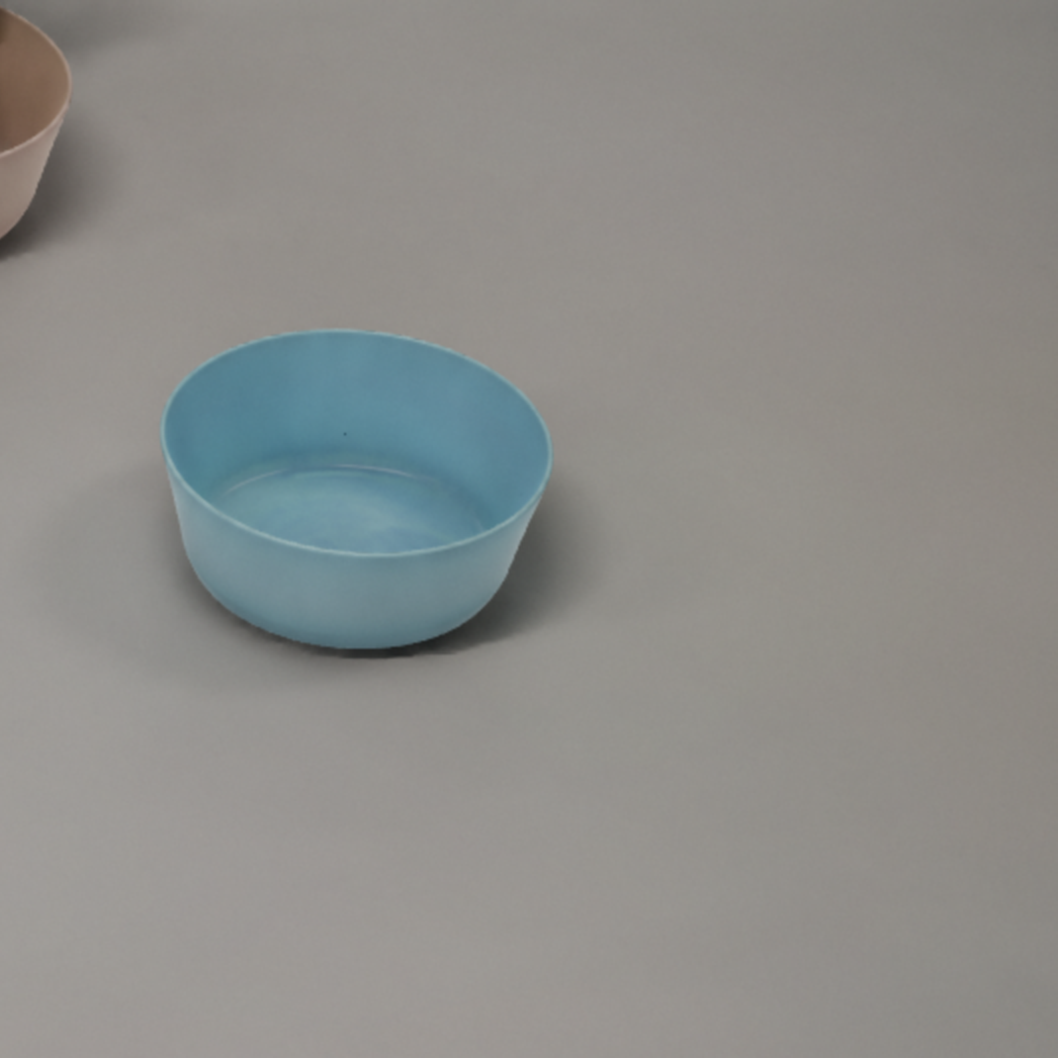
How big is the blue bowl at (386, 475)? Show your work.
True size ≈ 11.6 cm
Edges: (172, 488), (545, 488)
Size in the image = 545 − 172 = 373 px
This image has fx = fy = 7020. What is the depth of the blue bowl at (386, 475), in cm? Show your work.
Depth = focal length × true size / size in the image = 7020 × 11.6 / 373 = 218.3 cm
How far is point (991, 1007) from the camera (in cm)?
198.8
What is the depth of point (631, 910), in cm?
201.4
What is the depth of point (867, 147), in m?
2.348
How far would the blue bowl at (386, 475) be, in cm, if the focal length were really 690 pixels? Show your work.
Depth = focal length × true size / size in the image = 690 × 11.6 / 373 = 21.5 cm
